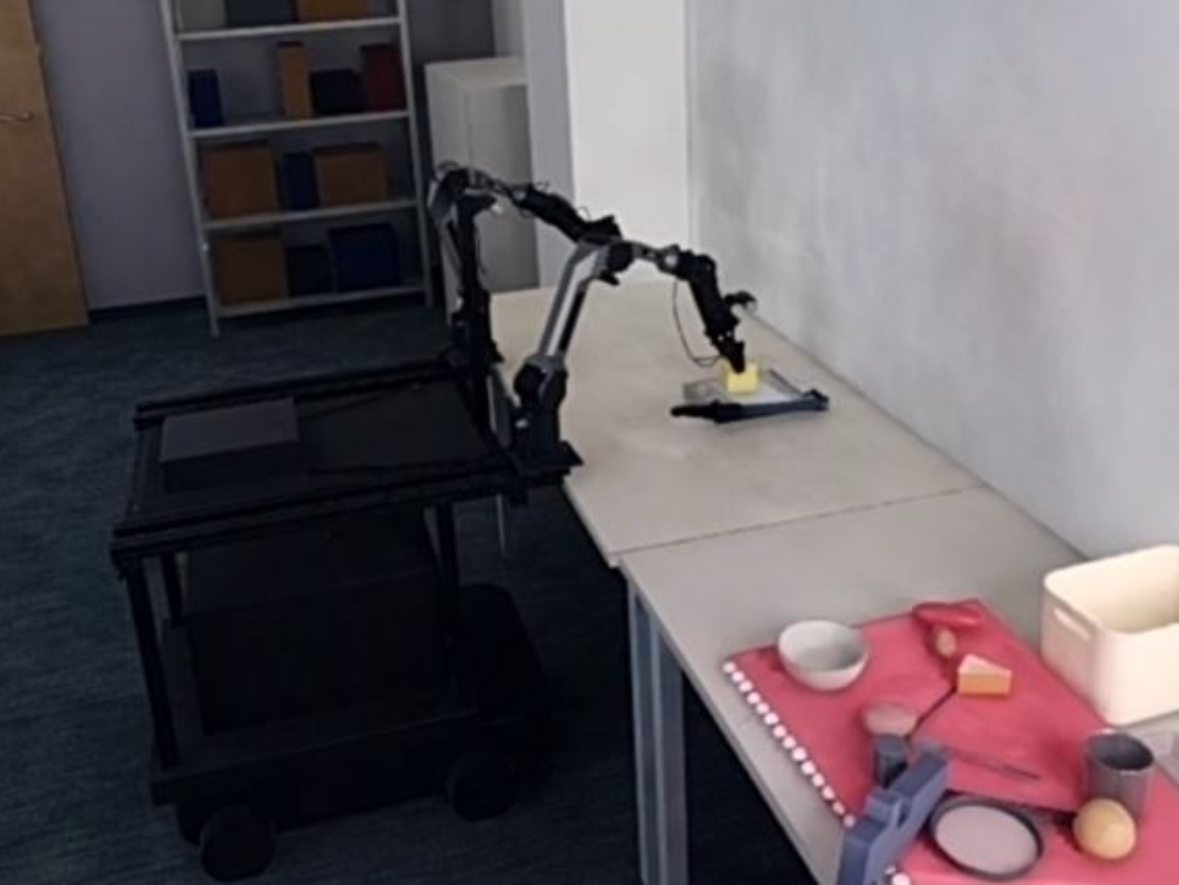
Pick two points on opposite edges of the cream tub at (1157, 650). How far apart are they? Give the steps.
True size ≈ 21.0 cm
Opposite edges: (1132, 552), (1172, 711)
Apparent size = √((1172 - 1132)² + (711 - 552)²) = 164 px
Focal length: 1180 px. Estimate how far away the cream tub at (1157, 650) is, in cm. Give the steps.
Distance = focal length · true size / apparent size = 1180 · 21.0 / 164 = 151.1 cm
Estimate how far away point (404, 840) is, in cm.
236.8
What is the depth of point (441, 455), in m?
2.341
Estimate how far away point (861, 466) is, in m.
2.186
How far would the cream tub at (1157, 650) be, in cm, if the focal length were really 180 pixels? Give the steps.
Distance = focal length · true size / apparent size = 180 · 21.0 / 164 = 23.0 cm
